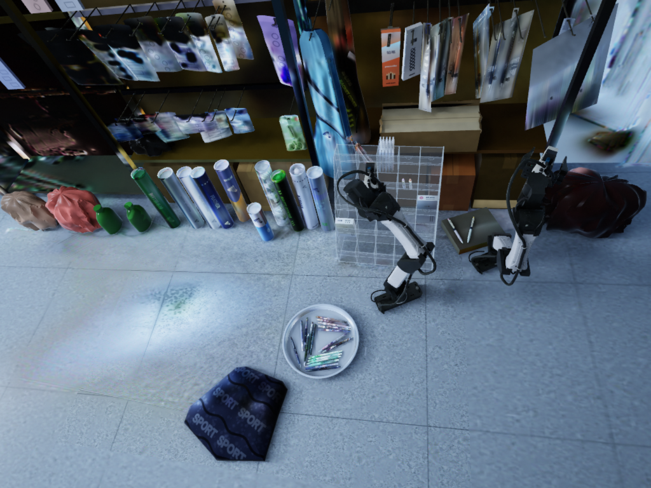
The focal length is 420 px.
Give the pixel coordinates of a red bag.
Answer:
(69, 211)

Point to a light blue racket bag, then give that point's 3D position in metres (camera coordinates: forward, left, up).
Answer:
[323,74], at (1.463, 0.006, 0.595)

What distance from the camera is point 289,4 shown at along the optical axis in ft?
5.166

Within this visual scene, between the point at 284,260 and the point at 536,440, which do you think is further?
the point at 284,260

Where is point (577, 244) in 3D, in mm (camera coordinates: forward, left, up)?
(1817, -1096, -1)

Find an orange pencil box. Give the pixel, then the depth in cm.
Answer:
(390, 60), 145.3 cm

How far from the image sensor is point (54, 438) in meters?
1.692

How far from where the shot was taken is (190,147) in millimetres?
2023

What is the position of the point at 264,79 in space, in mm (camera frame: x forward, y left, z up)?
(1875, 275, 737)

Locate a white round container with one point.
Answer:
(330,311)

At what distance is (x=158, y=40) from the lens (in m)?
1.555

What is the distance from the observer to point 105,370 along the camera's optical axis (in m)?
1.825

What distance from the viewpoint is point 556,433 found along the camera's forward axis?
4.727ft

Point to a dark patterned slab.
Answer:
(257, 398)

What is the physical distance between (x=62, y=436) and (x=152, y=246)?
3.015 feet

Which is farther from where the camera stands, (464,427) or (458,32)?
(464,427)

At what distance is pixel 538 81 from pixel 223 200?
1547 mm

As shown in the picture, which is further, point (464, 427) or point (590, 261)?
point (590, 261)

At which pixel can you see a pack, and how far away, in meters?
(195,22), 1.488 meters

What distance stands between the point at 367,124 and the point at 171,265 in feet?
3.856

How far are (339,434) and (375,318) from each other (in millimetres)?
481

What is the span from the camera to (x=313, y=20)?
1.616 metres

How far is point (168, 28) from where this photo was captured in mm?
1518
